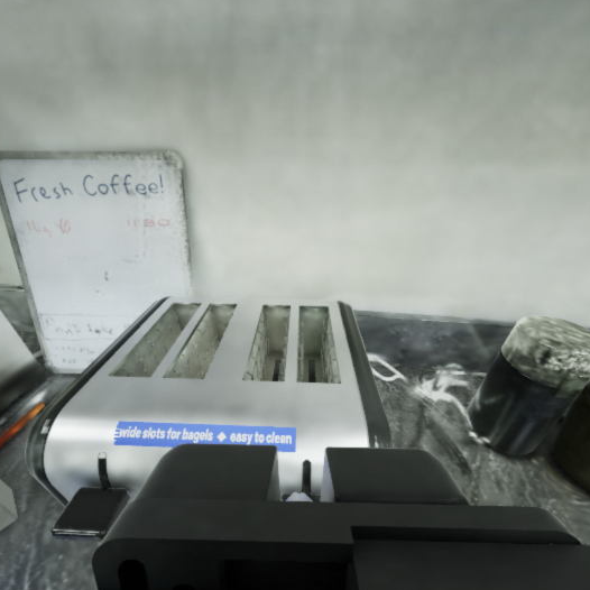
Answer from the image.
Prompt: Who's farther from the camera here, the black coffee grinder @ (558,351) or the orange-brown stick @ (26,417)? Format: JSON
Response: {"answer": "orange-brown stick"}

Prompt: which is deeper the spot at pixel (574,390) or the spot at pixel (3,94)
Format: JSON
Response: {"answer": "spot at pixel (3,94)"}

Prompt: Is the spot at pixel (358,315) more in the foreground than the spot at pixel (386,117)? Format: JSON
Response: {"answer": false}

Prompt: Compute the depth of the spot at pixel (524,309) in camera coordinates. [cm] Format: JSON
Response: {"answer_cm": 43.3}

Prompt: how far away is the spot at pixel (42,137) from the camera in this shot
[cm] Format: JSON
Response: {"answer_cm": 40.8}

Prompt: Guess how far the spot at pixel (116,386) is from the lens. [cm] Format: JSON
Response: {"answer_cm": 20.5}

